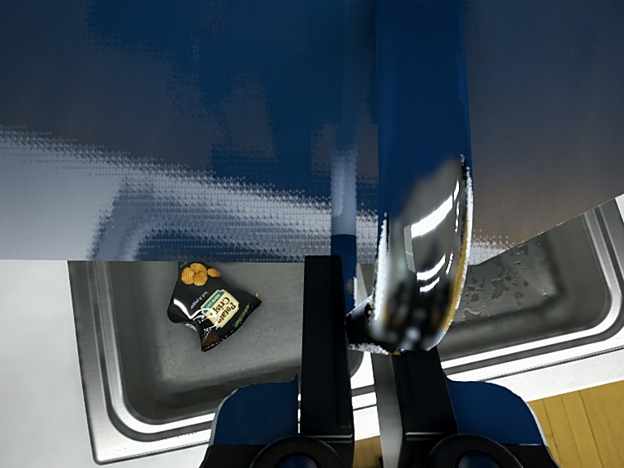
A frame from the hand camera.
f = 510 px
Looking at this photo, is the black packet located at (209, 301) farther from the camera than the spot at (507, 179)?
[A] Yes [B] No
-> [A] Yes
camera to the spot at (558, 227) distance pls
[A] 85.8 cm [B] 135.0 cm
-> [A] 85.8 cm
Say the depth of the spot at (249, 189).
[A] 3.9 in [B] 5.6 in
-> [A] 3.9 in
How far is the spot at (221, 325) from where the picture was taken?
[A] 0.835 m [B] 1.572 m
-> [A] 0.835 m
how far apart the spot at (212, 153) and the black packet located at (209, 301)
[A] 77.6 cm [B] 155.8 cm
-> [A] 77.6 cm
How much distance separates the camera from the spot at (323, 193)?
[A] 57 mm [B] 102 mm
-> [B] 102 mm
